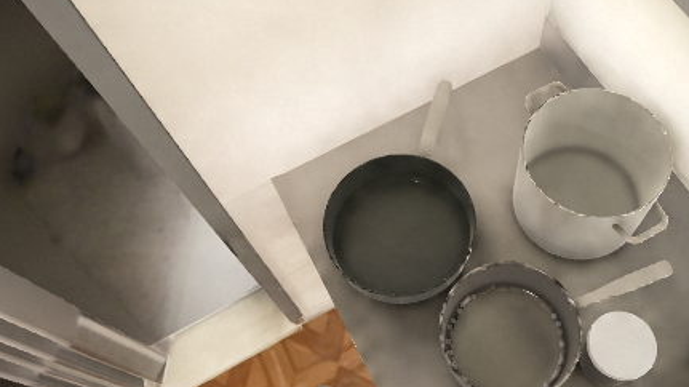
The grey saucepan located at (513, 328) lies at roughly 108.2 centimetres from the camera.
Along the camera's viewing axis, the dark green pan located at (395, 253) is 116.3 centimetres out.
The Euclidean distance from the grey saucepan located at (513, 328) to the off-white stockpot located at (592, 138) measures 35.7 centimetres.
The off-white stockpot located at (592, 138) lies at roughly 115.5 centimetres from the camera.
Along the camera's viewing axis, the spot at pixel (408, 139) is 125.4 centimetres out.
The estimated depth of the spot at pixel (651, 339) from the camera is 94.2 centimetres.
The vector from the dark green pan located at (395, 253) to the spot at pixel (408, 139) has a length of 22.2 centimetres.
